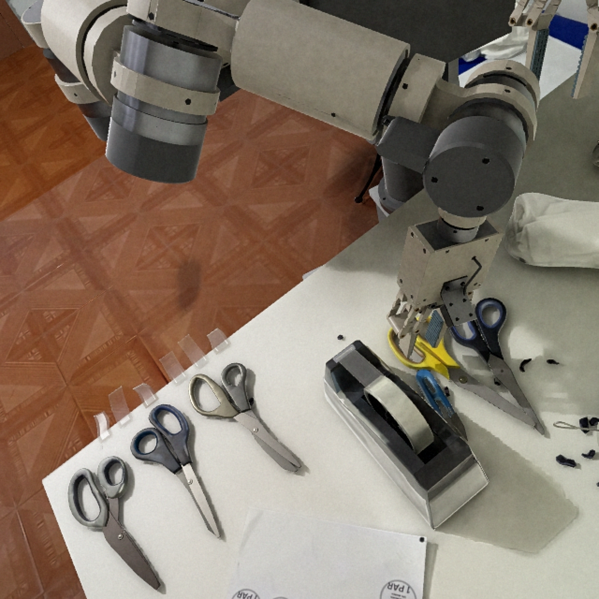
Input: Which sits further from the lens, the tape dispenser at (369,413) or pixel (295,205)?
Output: pixel (295,205)
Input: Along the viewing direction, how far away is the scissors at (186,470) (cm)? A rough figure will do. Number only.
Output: 66
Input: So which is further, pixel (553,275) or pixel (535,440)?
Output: pixel (553,275)
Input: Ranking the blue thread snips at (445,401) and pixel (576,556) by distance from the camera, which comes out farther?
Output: blue thread snips at (445,401)
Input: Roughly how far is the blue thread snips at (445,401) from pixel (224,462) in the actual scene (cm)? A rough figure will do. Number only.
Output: 29
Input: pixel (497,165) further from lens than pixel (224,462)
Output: no
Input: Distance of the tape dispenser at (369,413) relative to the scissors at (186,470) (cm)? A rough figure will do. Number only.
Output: 25
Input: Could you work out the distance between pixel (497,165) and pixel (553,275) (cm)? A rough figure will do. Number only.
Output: 45
